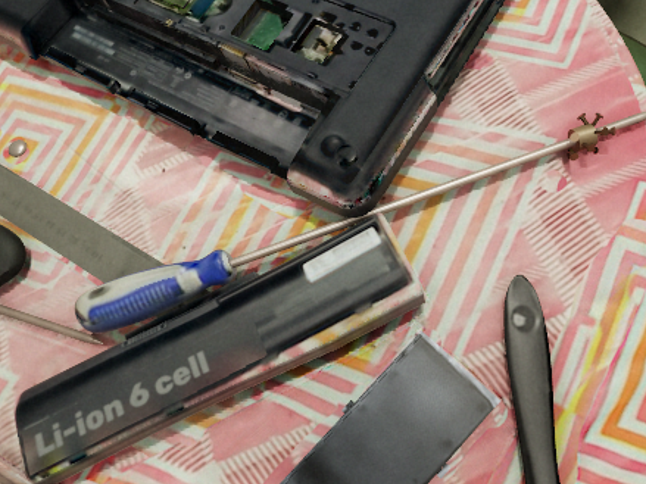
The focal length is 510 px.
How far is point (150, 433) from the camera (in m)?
0.249
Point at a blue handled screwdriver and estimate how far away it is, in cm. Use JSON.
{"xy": [219, 268], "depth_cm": 25.9}
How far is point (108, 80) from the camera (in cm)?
30.4
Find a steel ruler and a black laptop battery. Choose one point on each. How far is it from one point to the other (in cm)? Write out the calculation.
Steel ruler: at (96, 246), depth ≈ 29.3 cm
Black laptop battery: at (100, 403), depth ≈ 24.3 cm
Gap across the image ≈ 8.3 cm
Depth gap = 29.3 − 24.3 = 5.0 cm
Straight-line distance = √(gap across the image² + depth gap²) = √(8.3² + 5.0²) = 9.7 cm
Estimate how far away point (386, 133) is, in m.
0.256
